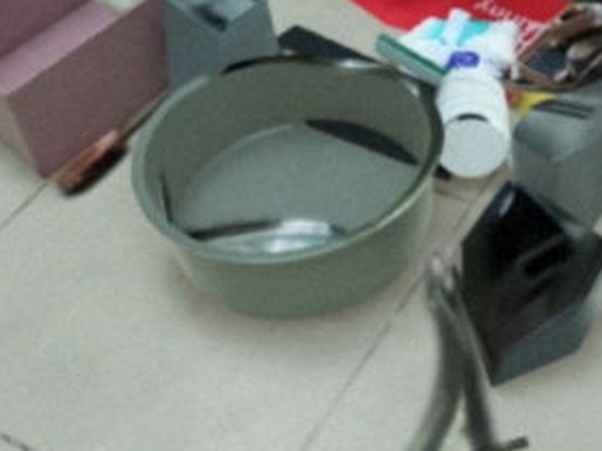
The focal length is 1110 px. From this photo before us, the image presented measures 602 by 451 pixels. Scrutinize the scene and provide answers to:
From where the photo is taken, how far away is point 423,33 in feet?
3.927

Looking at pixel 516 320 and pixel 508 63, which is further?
pixel 508 63

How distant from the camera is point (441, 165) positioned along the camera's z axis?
105.9 centimetres

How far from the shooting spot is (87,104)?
1.135 m

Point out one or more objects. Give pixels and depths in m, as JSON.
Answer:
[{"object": "black container", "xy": [544, 296], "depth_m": 0.886}, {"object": "white cylinder", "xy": [473, 115], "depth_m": 0.992}, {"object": "grey-green pot", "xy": [236, 130], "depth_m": 1.116}, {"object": "rose-gold case", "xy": [538, 67], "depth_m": 1.139}]

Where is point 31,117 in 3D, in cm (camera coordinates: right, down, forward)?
(-25.8, -10.4, 109.0)

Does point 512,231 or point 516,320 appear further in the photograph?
point 512,231

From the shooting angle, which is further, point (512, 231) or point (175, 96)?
point (175, 96)

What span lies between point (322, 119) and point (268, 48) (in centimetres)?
8.9

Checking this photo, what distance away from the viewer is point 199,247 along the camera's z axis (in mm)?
915

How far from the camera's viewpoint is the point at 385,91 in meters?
1.045

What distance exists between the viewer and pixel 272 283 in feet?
3.046

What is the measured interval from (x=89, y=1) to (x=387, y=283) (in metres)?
0.580

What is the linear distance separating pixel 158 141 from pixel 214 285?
15.5cm

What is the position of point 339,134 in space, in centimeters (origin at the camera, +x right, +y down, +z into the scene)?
(3.9, -9.1, 111.0)

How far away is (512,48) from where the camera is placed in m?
1.159

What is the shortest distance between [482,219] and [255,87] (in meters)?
0.261

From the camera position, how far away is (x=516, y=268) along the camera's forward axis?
922mm
